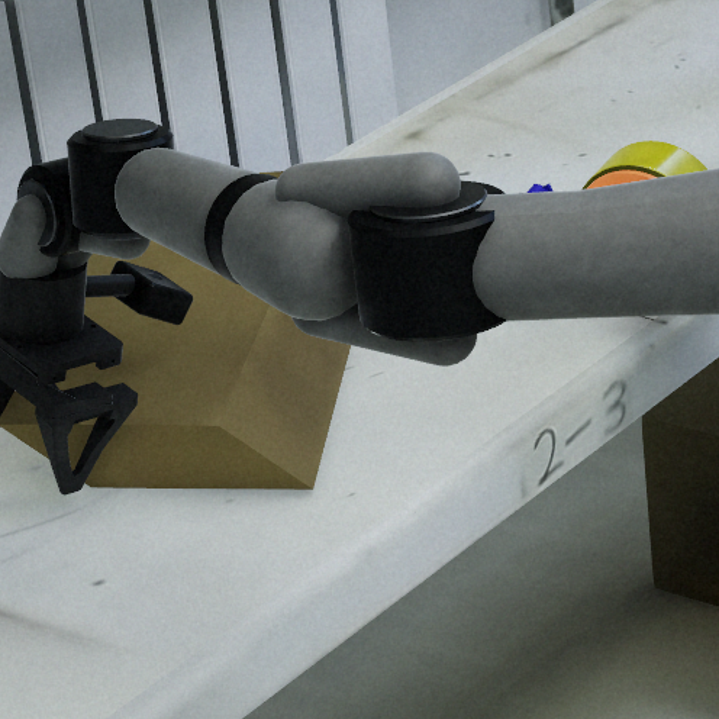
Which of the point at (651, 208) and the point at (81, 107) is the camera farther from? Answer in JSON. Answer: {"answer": "point at (81, 107)"}
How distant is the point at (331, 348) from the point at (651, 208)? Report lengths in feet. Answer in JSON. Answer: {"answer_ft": 1.9}
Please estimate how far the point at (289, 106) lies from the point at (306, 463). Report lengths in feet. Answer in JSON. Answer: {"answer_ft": 1.8}
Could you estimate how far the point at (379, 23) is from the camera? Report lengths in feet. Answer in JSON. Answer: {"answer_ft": 8.6}
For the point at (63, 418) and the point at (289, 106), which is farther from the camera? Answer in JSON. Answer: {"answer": "point at (289, 106)"}
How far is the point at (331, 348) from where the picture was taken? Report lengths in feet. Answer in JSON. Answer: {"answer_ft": 7.3}
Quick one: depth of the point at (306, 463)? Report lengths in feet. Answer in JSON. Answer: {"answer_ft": 6.8}
